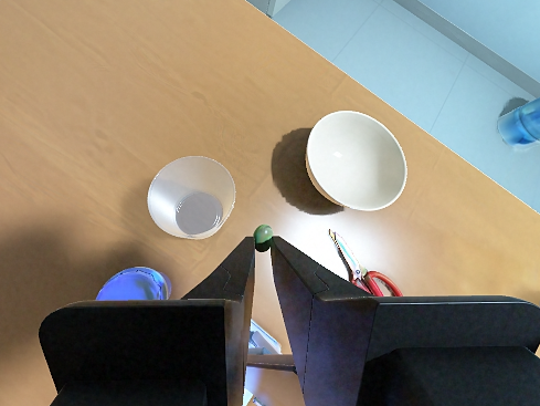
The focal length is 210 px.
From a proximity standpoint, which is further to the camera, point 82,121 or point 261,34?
point 261,34

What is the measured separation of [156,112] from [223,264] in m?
0.32

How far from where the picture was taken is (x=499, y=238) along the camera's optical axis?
1.326 feet

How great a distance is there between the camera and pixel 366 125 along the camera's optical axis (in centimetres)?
32.4

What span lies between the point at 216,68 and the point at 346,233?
0.34 m

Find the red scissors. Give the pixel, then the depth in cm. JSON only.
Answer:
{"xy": [345, 251], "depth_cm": 31.9}

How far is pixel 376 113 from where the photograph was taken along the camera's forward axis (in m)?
0.40

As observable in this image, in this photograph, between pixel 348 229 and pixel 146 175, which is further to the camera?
pixel 348 229

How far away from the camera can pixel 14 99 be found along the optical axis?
0.25m

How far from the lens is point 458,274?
0.37 metres

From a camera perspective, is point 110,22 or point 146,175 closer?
point 146,175

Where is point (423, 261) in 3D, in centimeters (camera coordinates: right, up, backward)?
(22.9, -8.6, -35.6)

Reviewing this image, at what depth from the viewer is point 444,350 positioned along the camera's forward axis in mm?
39

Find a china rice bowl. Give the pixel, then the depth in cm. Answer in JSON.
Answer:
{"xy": [377, 174], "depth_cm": 33.6}

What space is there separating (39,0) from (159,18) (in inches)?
7.30

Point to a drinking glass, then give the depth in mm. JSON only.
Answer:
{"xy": [184, 198], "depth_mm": 268}

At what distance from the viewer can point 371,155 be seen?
1.121 feet

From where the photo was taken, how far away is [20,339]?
0.21 m

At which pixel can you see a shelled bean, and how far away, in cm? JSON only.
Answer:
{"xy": [261, 239], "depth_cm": 10.2}

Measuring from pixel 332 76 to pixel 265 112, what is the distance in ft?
0.53

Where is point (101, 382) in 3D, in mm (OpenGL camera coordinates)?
(-28, -29, -34)
